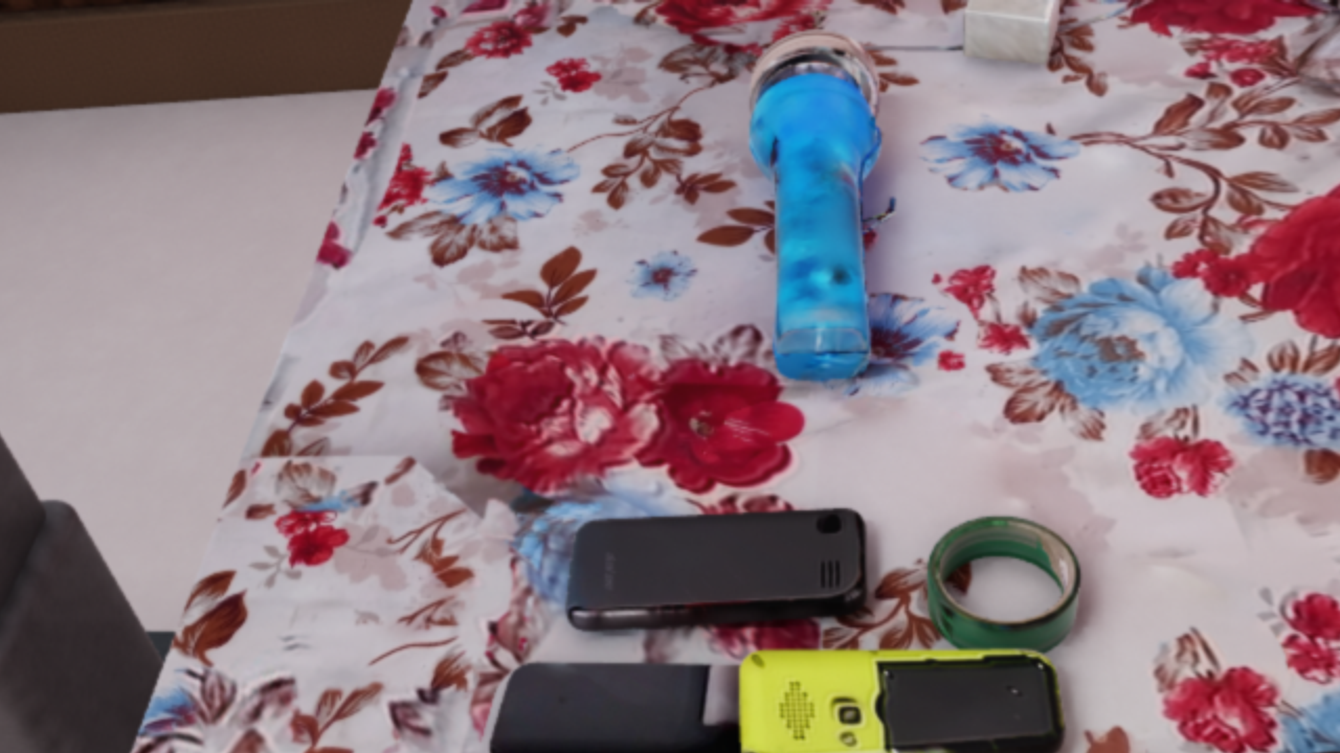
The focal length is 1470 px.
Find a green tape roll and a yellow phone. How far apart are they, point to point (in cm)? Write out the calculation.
Green tape roll: at (1052, 624), depth ≈ 48.8 cm
Yellow phone: at (874, 693), depth ≈ 47.3 cm
Offset across the image ≈ 6.4 cm
Depth offset = 48.8 − 47.3 = 1.5 cm
Total distance = √(offset across the image² + depth offset²) = √(6.4² + 1.5²) = 6.6 cm
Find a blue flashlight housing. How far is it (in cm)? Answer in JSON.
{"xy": [821, 132], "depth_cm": 65.9}
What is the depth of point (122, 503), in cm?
174.1
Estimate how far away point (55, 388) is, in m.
1.910
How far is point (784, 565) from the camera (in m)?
0.525
